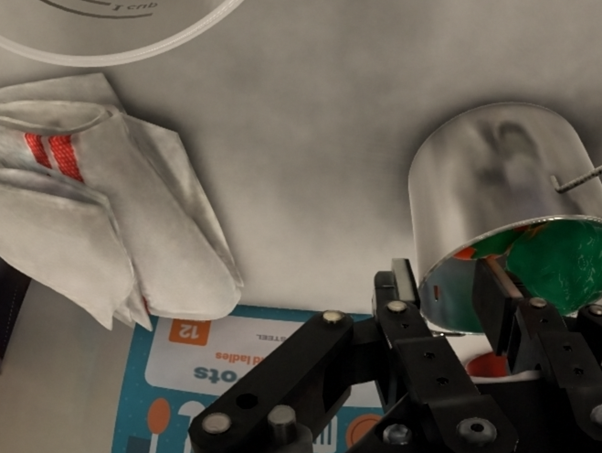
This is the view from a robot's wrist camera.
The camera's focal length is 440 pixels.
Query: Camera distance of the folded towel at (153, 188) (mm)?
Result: About 202 mm from the camera.
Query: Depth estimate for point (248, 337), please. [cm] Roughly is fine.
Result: Somewhere near 32 cm.
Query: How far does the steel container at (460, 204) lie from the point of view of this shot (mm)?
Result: Somewhere near 150 mm.
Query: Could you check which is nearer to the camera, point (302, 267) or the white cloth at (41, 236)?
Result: The white cloth at (41, 236) is in front.
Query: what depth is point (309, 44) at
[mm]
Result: About 158 mm.
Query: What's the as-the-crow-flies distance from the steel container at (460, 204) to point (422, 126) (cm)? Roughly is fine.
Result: 5 cm or so.
